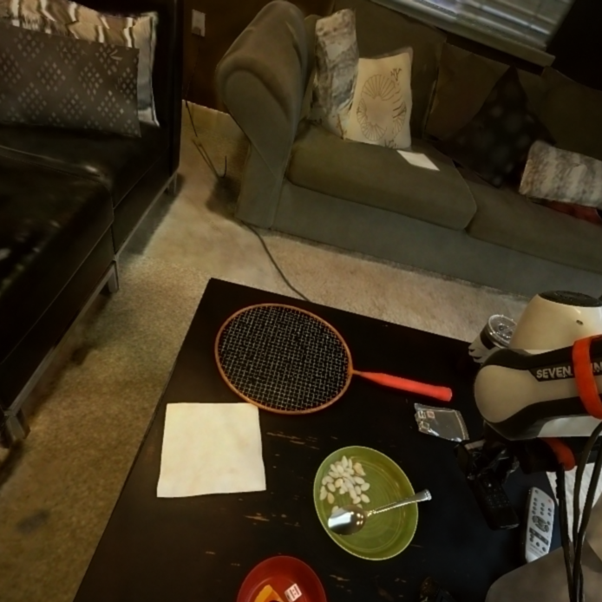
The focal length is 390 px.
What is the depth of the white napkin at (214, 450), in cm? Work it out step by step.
Real size ≈ 16.4 cm
Opposite edges: (162, 450), (261, 450)
Size in pixels = 261 − 162 = 99 px
Depth = focal length × real size ÷ size in pixels = 390 × 16.4 ÷ 99 = 64.6 cm
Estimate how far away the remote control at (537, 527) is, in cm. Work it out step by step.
Real size ≈ 5.5 cm
Opposite edges: (521, 525), (552, 529)
Size in pixels = √((552 − 521)² + (529 − 525)²) = 31 px
Depth = focal length × real size ÷ size in pixels = 390 × 5.5 ÷ 31 = 69.2 cm
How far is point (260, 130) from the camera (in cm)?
145.9
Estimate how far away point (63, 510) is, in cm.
88.8
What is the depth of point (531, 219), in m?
1.742
